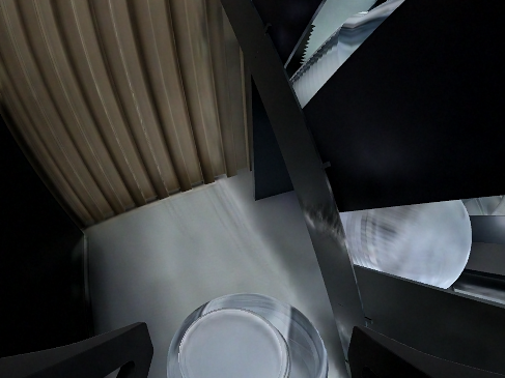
Q: For a straight-on approach to the surface at (311,70), what lateral and vertical repositioning does the gripper need first (cm)?
A: right: 3.6, up: 12.0
Q: Would moving the gripper 20 centimetres in its pointing direction leave it still before the surface at (311,70)? Yes or no?
A: No
Q: For a straight-on approach to the surface at (418,114), what lateral and vertical repositioning does the gripper need first (cm)?
A: right: 6.1, up: 7.9
Q: What's the approach distance from the fingertips to the surface at (458,288) (cm)?
A: 9.6
Q: So is the surface at (458,288) left of the fingers, or right of them?
A: right
Q: Would the gripper still be short of the surface at (418,114) after advancing 3.1 centimetres in the direction it points? Yes or no?
A: No
